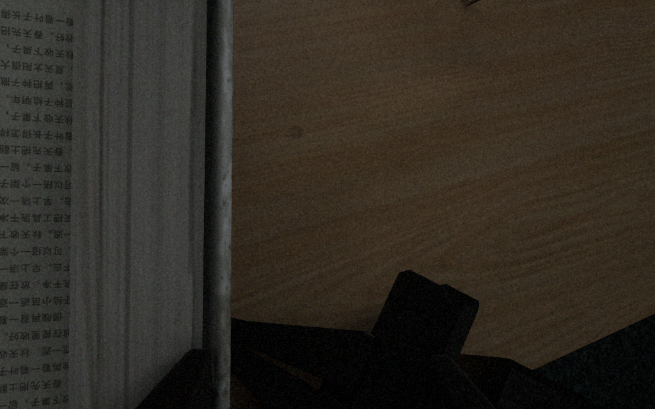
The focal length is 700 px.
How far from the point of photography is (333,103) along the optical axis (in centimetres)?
32.2

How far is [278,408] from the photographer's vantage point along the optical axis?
23.4cm

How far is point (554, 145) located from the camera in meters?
0.38

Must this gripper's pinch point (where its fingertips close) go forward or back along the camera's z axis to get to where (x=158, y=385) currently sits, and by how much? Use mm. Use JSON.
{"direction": "back", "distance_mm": 17}

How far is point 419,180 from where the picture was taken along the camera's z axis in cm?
34.3

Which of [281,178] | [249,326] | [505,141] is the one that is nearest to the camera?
[249,326]

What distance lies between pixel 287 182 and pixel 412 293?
0.09 metres

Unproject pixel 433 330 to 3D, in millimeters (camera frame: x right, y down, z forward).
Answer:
(37, 43, 242)

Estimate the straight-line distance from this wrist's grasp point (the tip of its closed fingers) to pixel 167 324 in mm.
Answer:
26

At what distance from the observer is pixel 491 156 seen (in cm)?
36.3

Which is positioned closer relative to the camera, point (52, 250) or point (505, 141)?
point (52, 250)

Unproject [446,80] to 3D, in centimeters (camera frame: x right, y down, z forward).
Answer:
(5.9, -6.2, 35.1)

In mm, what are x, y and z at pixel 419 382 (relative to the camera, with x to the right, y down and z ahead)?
(31, 61, 240)

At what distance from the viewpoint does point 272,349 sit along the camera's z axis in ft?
0.79

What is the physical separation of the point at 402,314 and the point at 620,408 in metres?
1.23

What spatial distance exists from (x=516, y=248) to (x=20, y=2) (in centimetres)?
25.9

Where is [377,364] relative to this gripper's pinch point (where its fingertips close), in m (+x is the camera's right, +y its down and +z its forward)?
(0.018, 0.026, 0.127)

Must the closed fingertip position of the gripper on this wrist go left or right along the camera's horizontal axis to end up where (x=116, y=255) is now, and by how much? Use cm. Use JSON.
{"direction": "left", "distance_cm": 3.2}

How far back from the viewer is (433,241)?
34.6 centimetres

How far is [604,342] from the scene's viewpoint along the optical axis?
1292 mm

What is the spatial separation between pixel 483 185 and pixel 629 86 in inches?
4.86

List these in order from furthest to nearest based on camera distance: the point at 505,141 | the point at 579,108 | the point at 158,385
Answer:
the point at 579,108
the point at 505,141
the point at 158,385

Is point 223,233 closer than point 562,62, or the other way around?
point 223,233

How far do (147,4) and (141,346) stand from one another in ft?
0.18

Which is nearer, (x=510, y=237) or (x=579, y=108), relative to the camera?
(x=510, y=237)

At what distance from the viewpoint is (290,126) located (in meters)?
0.31

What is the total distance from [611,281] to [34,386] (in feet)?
1.01
